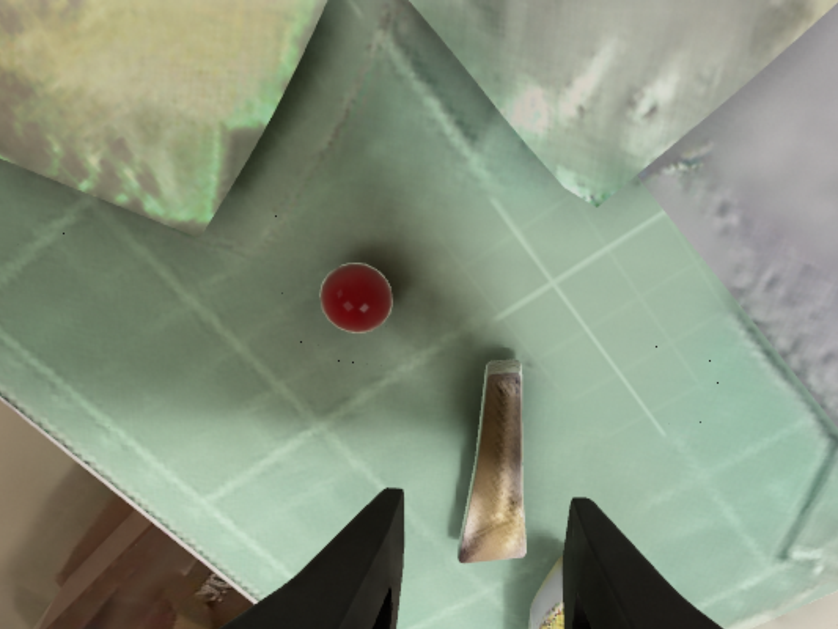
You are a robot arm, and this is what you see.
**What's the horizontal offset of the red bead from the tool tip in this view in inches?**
0.8 inches left

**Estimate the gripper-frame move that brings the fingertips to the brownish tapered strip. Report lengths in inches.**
0.0 inches right; 0.7 inches down; 0.6 inches forward

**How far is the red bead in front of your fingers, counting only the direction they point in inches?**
roughly 0.5 inches

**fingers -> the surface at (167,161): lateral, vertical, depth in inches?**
1.6 inches left; 2.1 inches up; 0.4 inches forward

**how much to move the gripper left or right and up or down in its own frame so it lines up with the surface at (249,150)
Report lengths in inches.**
1.2 inches left; 2.1 inches up

